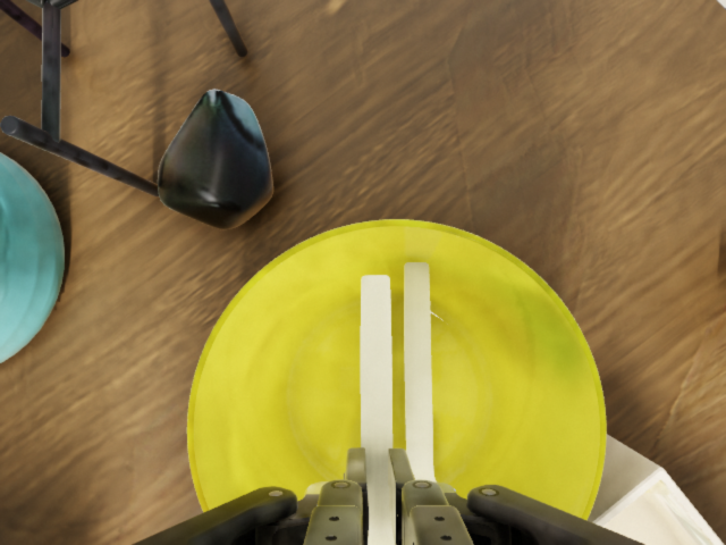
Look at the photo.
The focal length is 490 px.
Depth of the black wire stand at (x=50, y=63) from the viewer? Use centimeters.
18.1
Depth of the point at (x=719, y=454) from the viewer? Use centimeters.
27.1
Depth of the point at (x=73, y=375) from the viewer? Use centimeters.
27.2
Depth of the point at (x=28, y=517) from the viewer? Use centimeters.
27.0
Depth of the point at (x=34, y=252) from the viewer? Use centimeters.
24.3
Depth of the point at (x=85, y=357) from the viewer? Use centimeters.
27.2
